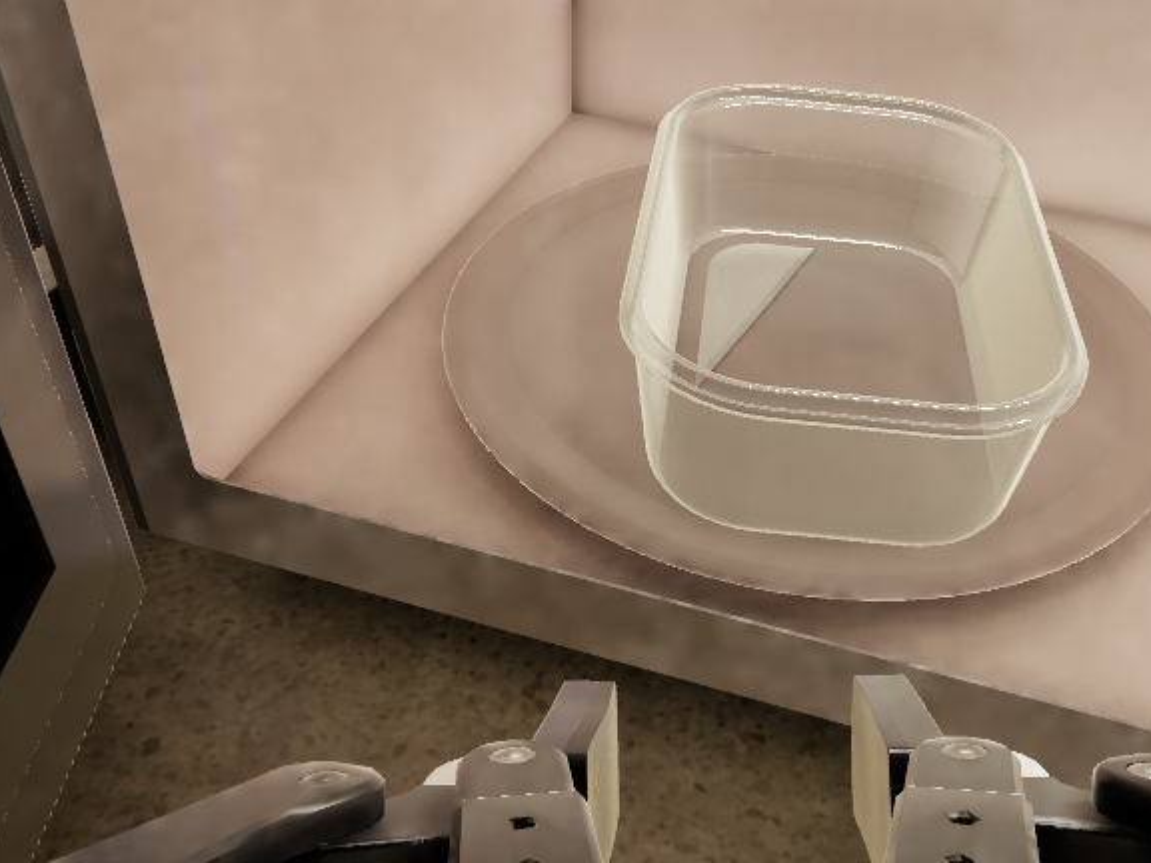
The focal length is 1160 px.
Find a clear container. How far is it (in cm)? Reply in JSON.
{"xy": [778, 478], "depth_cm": 31.8}
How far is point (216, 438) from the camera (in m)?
0.35
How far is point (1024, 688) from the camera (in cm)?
31.8
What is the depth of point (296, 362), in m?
0.38
